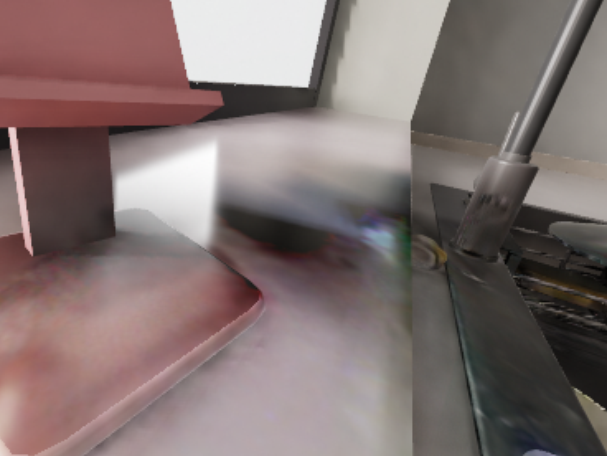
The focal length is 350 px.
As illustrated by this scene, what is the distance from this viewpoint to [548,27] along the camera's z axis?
122.9cm

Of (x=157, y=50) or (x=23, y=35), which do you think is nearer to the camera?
(x=23, y=35)

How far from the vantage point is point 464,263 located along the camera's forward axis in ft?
1.501

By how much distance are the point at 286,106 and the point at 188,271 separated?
2.082 feet

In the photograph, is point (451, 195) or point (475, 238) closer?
point (475, 238)

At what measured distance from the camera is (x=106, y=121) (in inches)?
2.94

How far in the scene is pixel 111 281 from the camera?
84mm

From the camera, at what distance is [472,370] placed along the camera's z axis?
0.283 m

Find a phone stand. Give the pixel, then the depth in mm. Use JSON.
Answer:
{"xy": [93, 278], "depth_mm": 83}

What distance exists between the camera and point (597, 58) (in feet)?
4.058

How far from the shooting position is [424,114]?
1372 millimetres

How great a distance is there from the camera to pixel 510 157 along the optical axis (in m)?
0.444

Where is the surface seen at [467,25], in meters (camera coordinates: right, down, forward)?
(0.488, -0.658, 1.260)

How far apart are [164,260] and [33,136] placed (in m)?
0.051

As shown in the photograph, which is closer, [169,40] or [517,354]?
[169,40]

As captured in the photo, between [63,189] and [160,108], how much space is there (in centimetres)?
4.0

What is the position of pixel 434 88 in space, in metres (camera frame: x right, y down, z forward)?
(0.413, -0.490, 1.338)

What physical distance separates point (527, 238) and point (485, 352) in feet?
1.903
